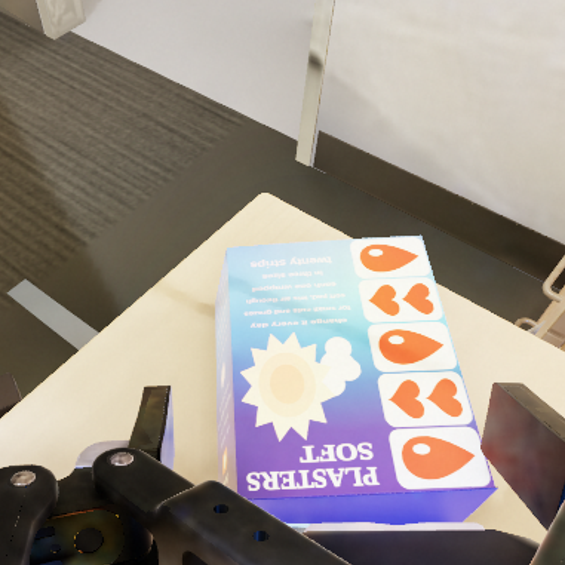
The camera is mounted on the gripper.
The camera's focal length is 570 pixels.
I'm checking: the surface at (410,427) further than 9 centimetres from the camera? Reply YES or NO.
YES.
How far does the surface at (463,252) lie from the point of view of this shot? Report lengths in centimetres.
135.1 centimetres.
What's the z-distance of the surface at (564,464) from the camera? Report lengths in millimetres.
128 millimetres.
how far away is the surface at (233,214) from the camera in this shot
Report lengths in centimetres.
138.7 centimetres.
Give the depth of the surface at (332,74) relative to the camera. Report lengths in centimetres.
133.4 centimetres.
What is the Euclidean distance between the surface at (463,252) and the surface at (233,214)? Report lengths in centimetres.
51.3 centimetres.
